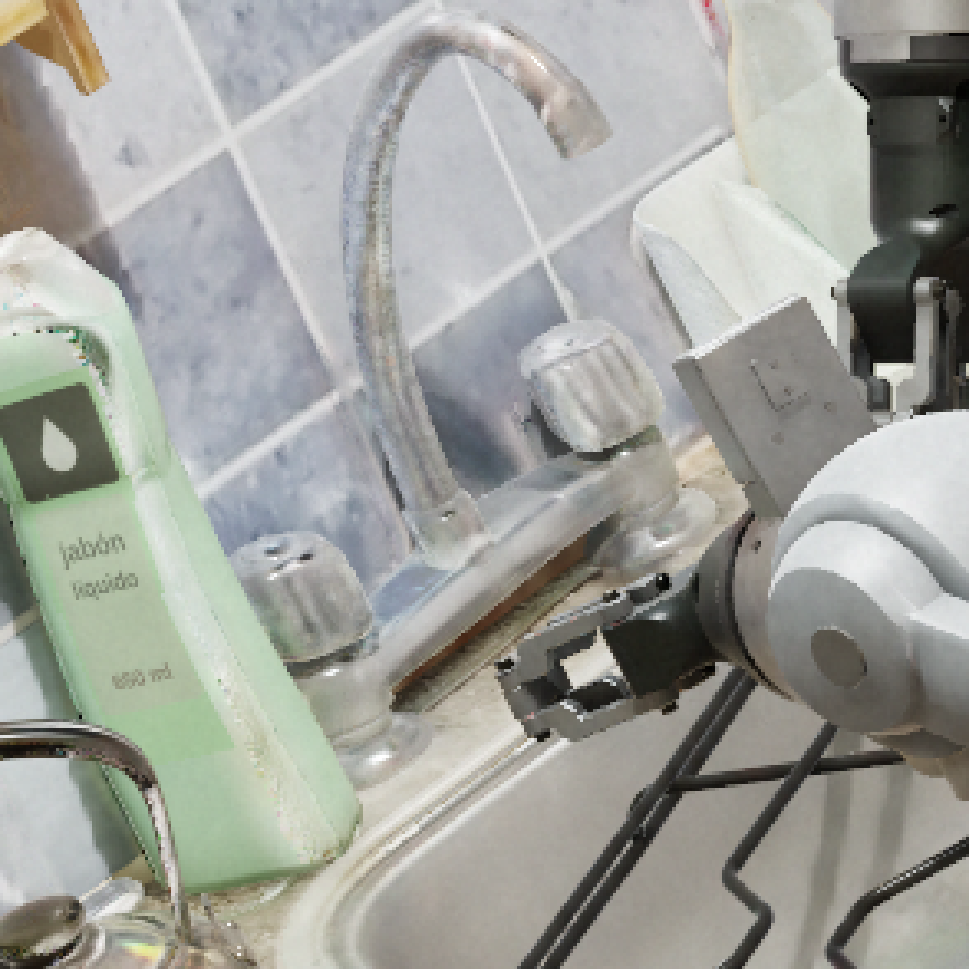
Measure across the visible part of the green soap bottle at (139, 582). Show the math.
Real span ≈ 7.1 cm
Edge pixels: (46, 626), (220, 545)
Span in pixels = √((220 - 46)² + (626 - 545)²) = 192 px
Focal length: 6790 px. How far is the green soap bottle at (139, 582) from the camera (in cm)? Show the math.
Distance = focal length · real span / span in pixels = 6790 · 7.1 / 192 = 251.1 cm
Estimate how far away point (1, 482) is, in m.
2.460
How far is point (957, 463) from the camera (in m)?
1.889
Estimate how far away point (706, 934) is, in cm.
257.7
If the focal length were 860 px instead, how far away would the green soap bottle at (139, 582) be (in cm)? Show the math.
Distance = focal length · real span / span in pixels = 860 · 7.1 / 192 = 31.8 cm
